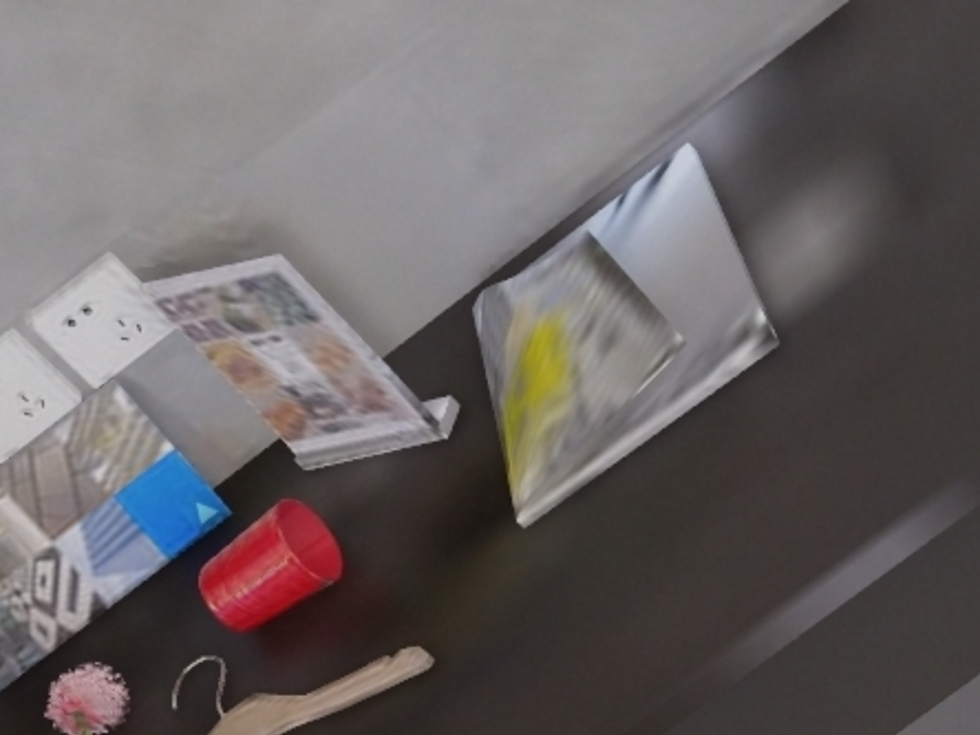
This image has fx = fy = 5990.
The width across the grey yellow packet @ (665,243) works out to 0.2 m.
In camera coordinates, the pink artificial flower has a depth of 4.6 m.
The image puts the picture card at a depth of 4.6 m.
